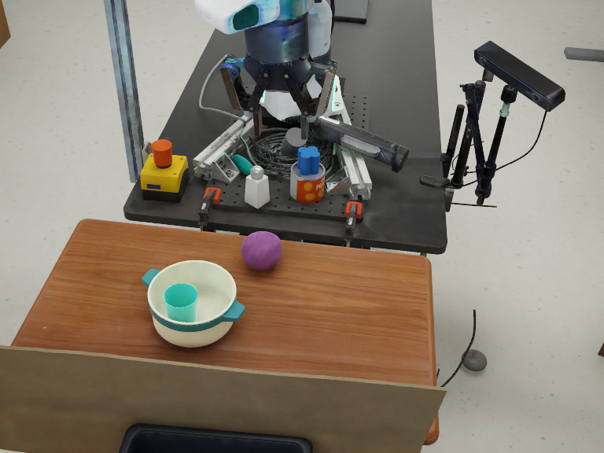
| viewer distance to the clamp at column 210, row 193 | 4.1 feet |
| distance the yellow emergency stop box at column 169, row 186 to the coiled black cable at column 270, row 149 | 0.8 feet |
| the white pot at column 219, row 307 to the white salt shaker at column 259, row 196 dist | 0.9 feet |
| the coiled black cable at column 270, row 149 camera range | 4.6 feet |
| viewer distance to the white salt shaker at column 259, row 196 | 4.1 feet |
